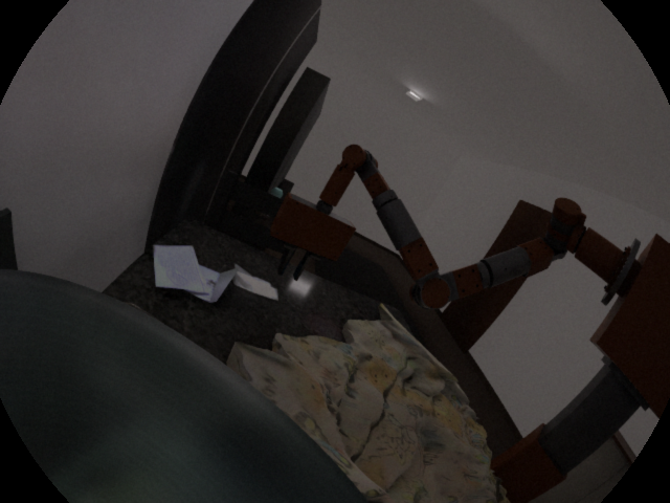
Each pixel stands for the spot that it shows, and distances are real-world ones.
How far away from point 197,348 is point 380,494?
0.756 feet

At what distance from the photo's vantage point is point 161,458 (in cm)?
10.5

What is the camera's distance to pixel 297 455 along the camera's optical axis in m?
0.128

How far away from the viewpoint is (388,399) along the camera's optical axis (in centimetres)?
43.5

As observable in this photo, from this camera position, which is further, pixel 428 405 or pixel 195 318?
pixel 428 405

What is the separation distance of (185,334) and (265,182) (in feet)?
5.704

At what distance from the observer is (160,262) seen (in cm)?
44.6

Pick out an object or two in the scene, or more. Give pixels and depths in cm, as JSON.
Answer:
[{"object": "white folded tissue", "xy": [267, 289], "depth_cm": 58.6}, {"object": "white folded paper sheet", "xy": [214, 278], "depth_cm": 51.4}]

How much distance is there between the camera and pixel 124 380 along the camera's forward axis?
0.396ft

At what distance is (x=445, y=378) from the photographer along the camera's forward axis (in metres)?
0.511

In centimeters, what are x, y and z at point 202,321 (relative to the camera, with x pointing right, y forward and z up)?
(-23.7, 39.7, -12.5)

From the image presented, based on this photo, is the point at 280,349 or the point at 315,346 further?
the point at 315,346

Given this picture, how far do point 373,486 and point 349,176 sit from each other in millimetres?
489

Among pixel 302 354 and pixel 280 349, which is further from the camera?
pixel 302 354

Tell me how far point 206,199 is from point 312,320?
48.73 inches

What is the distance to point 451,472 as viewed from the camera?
0.271m

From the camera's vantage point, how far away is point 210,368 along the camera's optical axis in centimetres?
15.0

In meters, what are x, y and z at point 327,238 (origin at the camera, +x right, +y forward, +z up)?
(-0.016, 0.526, 0.027)
